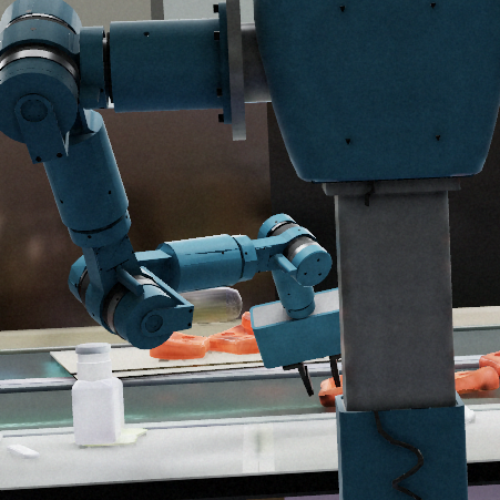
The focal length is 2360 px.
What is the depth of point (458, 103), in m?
2.623
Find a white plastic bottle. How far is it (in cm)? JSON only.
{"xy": [103, 414], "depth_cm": 309.4}
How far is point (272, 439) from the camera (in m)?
3.115
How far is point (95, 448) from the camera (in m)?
3.095
